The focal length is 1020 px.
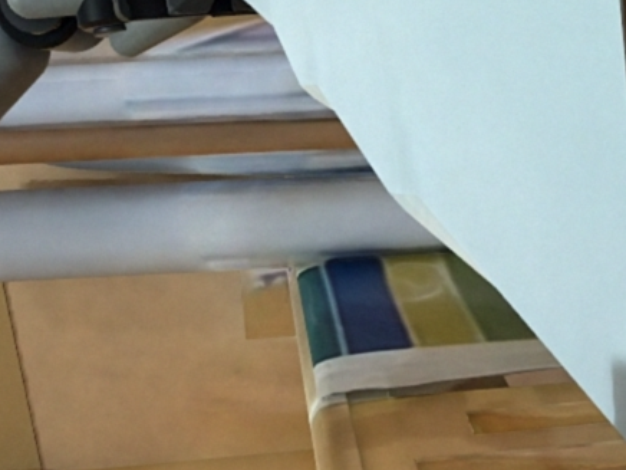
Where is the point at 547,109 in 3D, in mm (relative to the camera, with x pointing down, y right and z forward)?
(-14, 27, 117)

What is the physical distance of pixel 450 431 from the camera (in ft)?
4.125

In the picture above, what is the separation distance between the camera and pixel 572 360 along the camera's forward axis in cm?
13.4

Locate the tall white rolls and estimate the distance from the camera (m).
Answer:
[264,233], 1.722 m

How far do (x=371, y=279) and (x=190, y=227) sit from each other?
0.312 meters

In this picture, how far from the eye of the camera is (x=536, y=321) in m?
0.147

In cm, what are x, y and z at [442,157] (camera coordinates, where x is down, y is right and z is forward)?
(-1.3, 2.3, 18.1)

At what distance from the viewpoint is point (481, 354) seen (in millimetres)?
1398

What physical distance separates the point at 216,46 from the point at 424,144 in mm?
1600

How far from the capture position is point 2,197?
1774mm

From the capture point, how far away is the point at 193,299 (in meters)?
1.987

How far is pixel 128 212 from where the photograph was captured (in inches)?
68.37

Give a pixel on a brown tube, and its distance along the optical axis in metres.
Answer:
(221,141), 1.626 metres

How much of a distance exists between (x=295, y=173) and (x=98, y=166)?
345 millimetres

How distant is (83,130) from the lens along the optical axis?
162.3 centimetres
